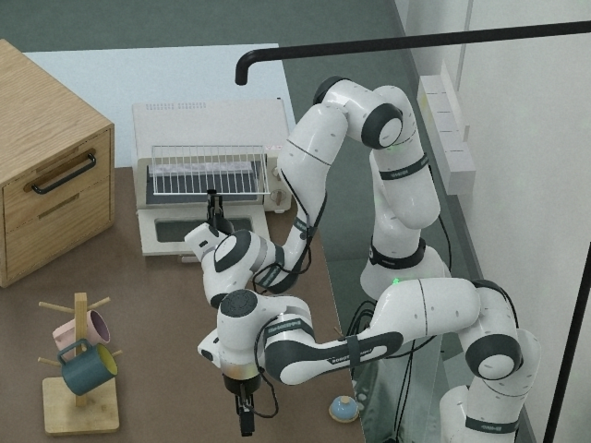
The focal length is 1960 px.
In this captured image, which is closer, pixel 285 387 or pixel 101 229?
pixel 285 387

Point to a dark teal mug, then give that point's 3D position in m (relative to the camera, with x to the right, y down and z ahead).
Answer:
[89,363], at (-0.431, 0.296, 4.094)

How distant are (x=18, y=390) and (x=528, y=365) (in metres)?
1.18

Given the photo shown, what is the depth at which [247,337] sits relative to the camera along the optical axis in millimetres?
3659

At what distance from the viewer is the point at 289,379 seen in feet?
11.89

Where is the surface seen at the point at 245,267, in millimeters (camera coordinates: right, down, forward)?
(-108, 98, 4204)

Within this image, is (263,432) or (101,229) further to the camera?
(101,229)

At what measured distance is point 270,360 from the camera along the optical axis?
3.62 m

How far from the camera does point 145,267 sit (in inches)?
181.70

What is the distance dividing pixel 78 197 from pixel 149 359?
1.412ft

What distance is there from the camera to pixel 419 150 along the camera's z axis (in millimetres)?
4429

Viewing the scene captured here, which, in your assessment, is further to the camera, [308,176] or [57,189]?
[57,189]

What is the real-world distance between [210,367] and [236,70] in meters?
0.94

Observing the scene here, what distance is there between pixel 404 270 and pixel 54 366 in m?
0.88

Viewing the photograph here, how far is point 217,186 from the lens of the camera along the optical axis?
4788mm

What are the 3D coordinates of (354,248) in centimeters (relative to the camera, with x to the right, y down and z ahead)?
(17.4, 8.1, 579.8)

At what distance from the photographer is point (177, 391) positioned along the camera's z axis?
4339 millimetres

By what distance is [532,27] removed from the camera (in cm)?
378.1
